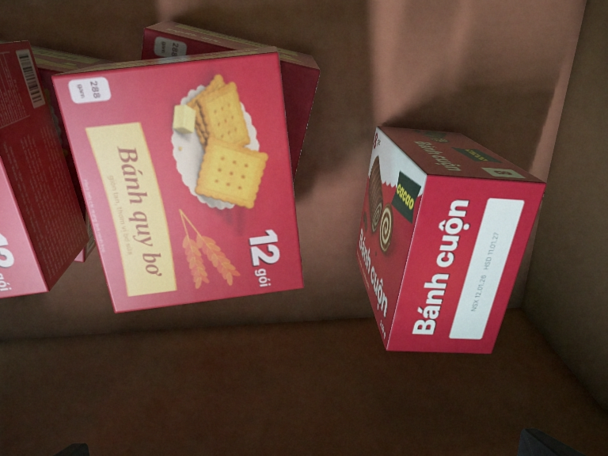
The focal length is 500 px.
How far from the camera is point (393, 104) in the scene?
0.334 m

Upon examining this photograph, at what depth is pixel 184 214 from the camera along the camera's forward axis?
0.739ft

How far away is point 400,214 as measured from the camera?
260 millimetres

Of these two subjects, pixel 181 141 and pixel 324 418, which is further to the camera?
pixel 324 418

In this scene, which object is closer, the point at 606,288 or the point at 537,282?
the point at 606,288

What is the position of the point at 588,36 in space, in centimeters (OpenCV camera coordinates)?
(17.7, -11.9, 31.3)

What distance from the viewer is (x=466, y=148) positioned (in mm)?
296

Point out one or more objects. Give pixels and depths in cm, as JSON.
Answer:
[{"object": "biscuit box", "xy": [222, 151], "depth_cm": 21.6}, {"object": "red snack box", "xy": [461, 239], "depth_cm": 24.4}]

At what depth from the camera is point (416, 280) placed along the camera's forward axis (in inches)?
9.86

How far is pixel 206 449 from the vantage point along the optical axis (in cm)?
28.7

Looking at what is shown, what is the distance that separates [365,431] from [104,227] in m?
0.186

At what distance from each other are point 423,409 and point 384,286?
0.091 metres

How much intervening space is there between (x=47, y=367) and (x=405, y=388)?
0.821ft

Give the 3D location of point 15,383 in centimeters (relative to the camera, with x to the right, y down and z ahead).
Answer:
(-19.7, 10.6, 34.4)

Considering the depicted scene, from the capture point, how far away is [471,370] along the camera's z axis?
34.0cm

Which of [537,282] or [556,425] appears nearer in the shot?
[556,425]

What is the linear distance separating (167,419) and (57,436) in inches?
2.51

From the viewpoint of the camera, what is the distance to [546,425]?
29.3 centimetres
